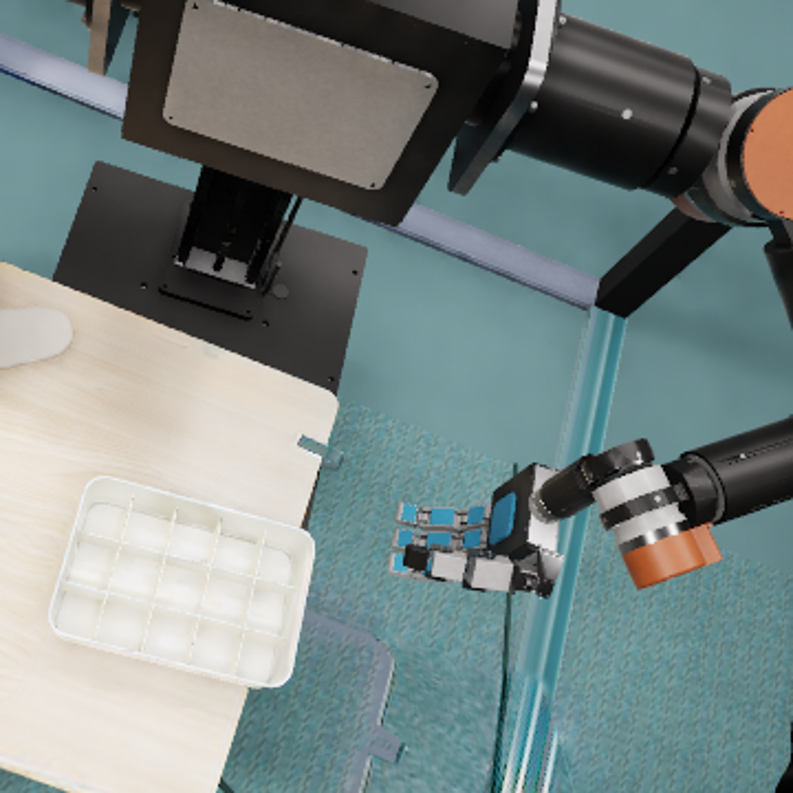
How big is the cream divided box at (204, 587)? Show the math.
Physical span ≈ 30.3 cm
Edge pixels: (66, 553), (303, 612)
Apparent span = √((303 − 66)² + (612 − 553)²) = 244 px
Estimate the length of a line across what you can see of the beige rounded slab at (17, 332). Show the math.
Physical span ≈ 8.0 cm
Edge pixels: (16, 308), (20, 365)
Apparent span = √((20 − 16)² + (365 − 308)²) = 57 px
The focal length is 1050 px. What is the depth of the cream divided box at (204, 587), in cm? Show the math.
Distance from the camera = focal length × physical span ÷ apparent span = 1050 × 30.3 ÷ 244 = 130.4 cm
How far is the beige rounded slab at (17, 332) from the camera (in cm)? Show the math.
Distance from the camera = focal length × physical span ÷ apparent span = 1050 × 8.0 ÷ 57 = 147.4 cm
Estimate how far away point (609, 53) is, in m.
0.95
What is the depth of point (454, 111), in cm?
93.9
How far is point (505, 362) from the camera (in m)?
2.33
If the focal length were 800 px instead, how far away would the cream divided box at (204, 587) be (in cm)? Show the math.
Distance from the camera = focal length × physical span ÷ apparent span = 800 × 30.3 ÷ 244 = 99.3 cm
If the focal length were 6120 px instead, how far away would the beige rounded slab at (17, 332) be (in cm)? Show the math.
Distance from the camera = focal length × physical span ÷ apparent span = 6120 × 8.0 ÷ 57 = 858.9 cm
